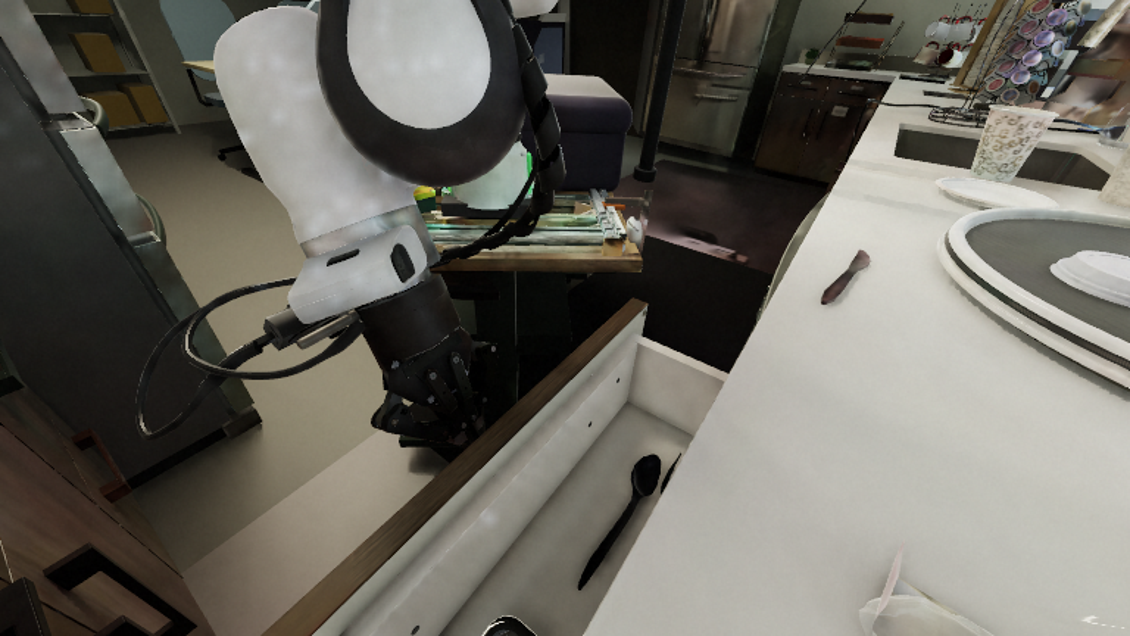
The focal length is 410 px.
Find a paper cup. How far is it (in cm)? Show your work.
Location: (1010, 139)
Opposite edges: (1003, 180), (1025, 107)
Size in pixels = sqrt((1025 - 1003)^2 + (180 - 107)^2) = 76 px
True size: about 13.5 cm
Distance = focal length * true size / size in pixels = 410 * 13.5 / 76 = 72.8 cm
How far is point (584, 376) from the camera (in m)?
0.368
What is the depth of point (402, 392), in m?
0.320
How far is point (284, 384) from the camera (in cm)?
142.3
